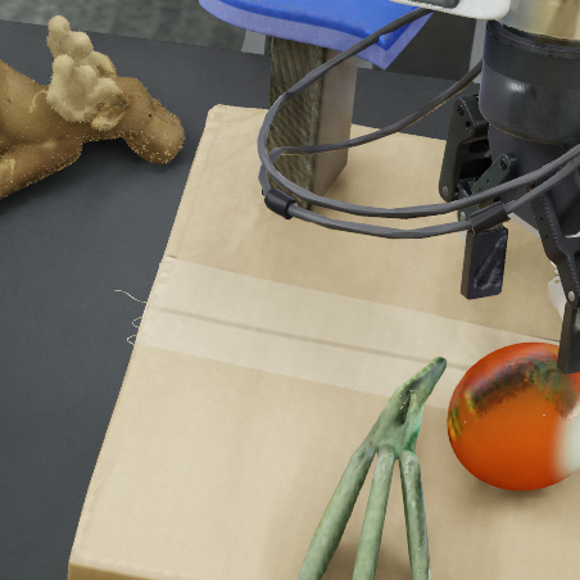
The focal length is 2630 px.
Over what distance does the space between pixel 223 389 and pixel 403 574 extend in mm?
147

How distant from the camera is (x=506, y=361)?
1305 mm

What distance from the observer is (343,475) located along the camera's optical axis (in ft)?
4.173

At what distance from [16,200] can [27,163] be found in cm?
2.9

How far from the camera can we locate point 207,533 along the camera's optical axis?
4.270 ft

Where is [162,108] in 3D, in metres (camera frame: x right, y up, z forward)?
(-0.091, 0.130, 1.884)

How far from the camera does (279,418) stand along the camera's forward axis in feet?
4.456

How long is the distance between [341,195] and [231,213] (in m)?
0.065

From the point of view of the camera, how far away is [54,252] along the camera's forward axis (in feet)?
5.944

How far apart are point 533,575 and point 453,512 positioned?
53 millimetres

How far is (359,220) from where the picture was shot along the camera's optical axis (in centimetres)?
147.0

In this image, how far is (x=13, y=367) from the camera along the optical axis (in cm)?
173.2

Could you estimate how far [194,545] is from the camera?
129.5cm

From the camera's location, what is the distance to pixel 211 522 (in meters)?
1.306

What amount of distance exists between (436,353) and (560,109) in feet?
0.694

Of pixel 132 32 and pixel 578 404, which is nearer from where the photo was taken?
pixel 578 404

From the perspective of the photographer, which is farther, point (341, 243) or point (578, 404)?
point (341, 243)

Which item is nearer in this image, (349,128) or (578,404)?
(578,404)

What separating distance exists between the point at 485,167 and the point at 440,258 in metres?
0.112

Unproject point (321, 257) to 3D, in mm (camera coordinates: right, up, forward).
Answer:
(17, 18, 1446)

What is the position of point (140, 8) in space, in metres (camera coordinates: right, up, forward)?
(-0.179, 0.338, 3.155)

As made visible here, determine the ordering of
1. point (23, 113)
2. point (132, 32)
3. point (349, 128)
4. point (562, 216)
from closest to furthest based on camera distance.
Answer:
point (562, 216)
point (349, 128)
point (23, 113)
point (132, 32)

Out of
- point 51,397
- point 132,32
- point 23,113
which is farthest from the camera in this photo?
point 132,32
